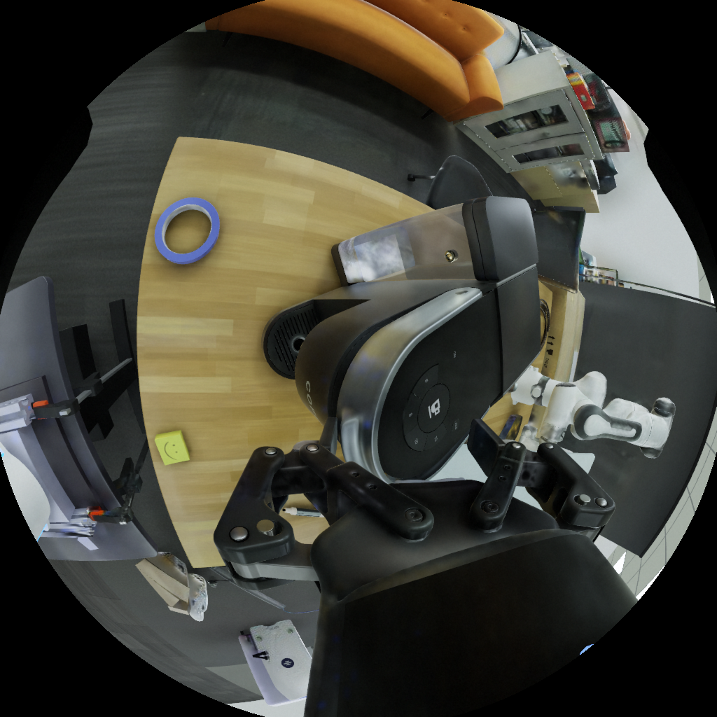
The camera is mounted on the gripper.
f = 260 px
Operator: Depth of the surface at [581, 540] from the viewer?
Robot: 27 mm.
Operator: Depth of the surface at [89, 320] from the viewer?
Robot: 628 mm.
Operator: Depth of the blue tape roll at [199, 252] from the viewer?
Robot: 295 mm.
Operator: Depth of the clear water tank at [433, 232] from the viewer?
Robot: 225 mm.
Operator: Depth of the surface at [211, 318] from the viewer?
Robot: 345 mm.
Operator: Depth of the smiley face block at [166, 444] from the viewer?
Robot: 322 mm.
